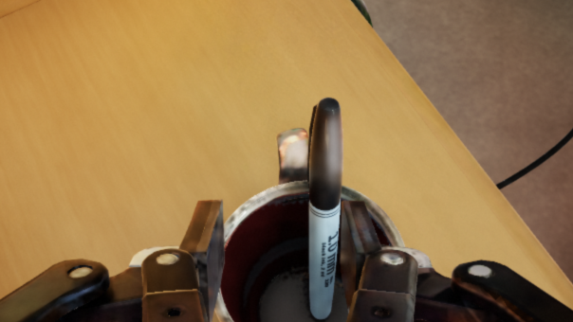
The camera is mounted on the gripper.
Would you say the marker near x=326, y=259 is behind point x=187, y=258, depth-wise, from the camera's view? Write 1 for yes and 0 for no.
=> 1
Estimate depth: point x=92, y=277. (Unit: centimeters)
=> 14 centimeters
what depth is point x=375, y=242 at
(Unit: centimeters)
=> 16 centimeters
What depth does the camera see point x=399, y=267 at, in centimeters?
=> 14 centimeters
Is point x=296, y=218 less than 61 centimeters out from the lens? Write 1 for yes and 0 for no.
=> 1
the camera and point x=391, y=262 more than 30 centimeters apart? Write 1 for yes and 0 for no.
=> 0
